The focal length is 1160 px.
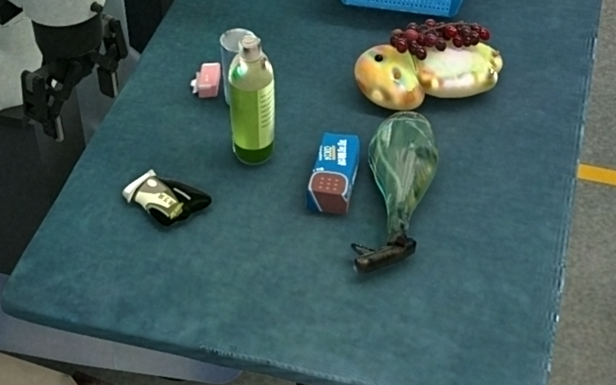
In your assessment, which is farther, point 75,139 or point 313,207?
point 75,139

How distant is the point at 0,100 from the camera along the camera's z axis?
5.638 feet

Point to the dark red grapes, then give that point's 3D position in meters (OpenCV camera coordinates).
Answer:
[455, 33], at (0.220, -0.237, 1.721)

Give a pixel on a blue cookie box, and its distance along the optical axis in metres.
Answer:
[340,157], 1.627 metres

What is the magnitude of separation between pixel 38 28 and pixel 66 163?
68.9 cm

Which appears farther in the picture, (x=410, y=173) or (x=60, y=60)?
(x=410, y=173)

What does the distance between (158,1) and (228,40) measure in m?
0.495

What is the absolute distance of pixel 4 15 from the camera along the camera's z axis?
1.235m

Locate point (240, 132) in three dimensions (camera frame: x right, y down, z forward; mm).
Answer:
(-95, -85, 1626)

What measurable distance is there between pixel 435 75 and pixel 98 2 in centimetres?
65.4

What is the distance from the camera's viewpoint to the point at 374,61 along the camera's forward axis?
67.92 inches

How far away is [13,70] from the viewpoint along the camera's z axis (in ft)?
5.582

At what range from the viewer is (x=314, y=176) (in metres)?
1.600

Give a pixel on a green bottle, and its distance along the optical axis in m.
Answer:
[256,130], 1.618 m

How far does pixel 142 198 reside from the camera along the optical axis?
1.602 metres

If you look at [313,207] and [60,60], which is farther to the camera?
[313,207]

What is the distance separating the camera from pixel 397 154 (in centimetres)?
159.0

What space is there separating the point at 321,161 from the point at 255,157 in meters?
0.101

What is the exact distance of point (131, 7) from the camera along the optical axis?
219.0cm

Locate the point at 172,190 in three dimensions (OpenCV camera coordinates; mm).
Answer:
(-187, -3, 1602)
